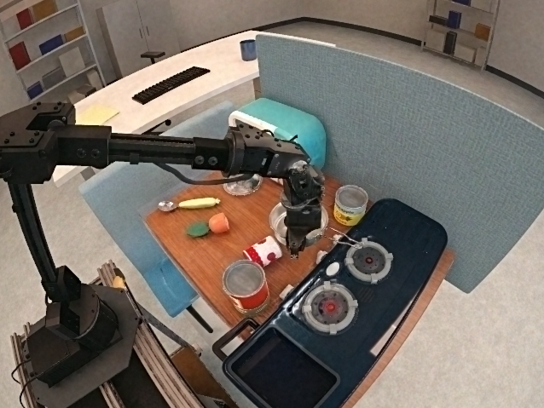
Prompt: Out of the dark blue toy stove near (353,335) and the silver saucepan near (309,240), which is closer in?
Response: dark blue toy stove

Prompt: From where this photo was taken, how far away is the red tomato sauce can near (249,289) (centimetres)?
Response: 40.8

Prompt: In three-dimensional space, how far apart are the point at (26,278) and the dark blue toy stove near (353,335) (centimetres)?
Response: 199.7

Prompt: Quick one: depth of the black keyboard near (172,81) (centimetres)?
Response: 111.4

Prompt: Report the depth value at the yellow pineapple can near (350,206). Answer in centimetres.
Response: 53.5

Prompt: What's the range from the camera to the point at (152,255) (centimetres)?
Response: 81.9

Prompt: Please compare the point at (332,89) and the point at (500,131) and say which is nearer to the camera.
Response: point at (500,131)

Prompt: Tell me the distance from the viewpoint to the point at (330,145). Answer in centimetres.
Response: 62.0

